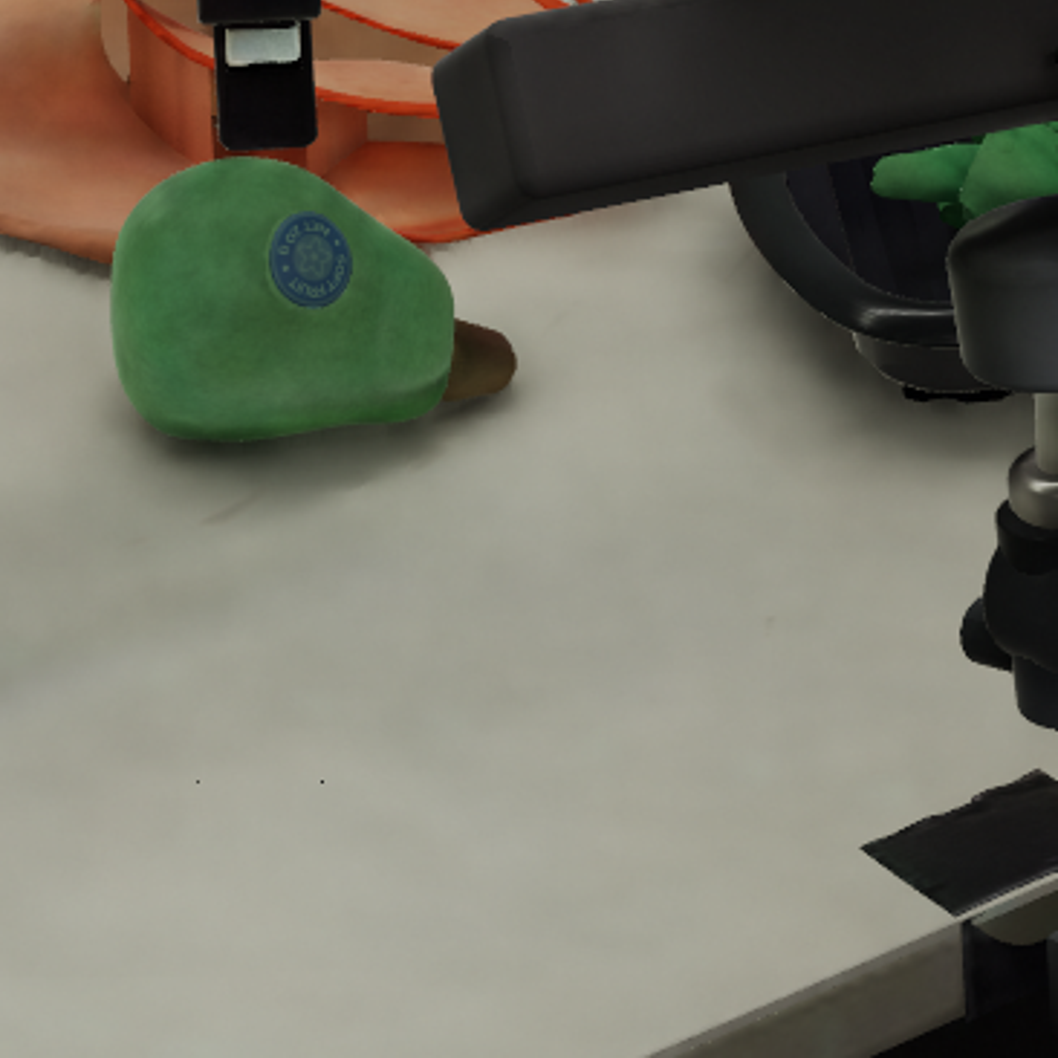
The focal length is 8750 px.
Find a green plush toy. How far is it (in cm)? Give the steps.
Location: (200, 284)
Edges: (110, 315), (441, 273)
Size in the image = √((441 - 110)² + (315 - 273)²) = 334 px
True size ≈ 7.9 cm
Depth = focal length · true size / size in the image = 8750 · 7.9 / 334 = 207.0 cm
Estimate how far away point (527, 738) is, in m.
1.933
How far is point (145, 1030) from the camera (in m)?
1.848
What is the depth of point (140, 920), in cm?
188.2
